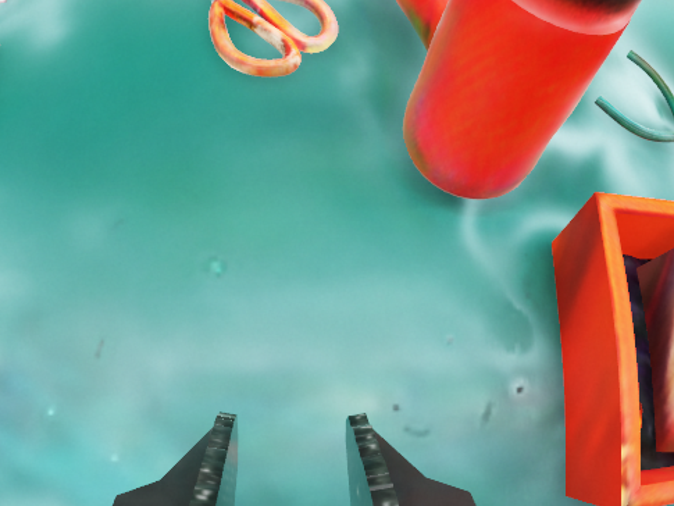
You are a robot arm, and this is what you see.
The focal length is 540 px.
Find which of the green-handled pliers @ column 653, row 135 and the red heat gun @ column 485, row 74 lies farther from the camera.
green-handled pliers
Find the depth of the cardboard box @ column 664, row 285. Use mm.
224
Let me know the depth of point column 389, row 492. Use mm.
64
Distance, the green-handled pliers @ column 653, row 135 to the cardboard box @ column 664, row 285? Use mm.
120
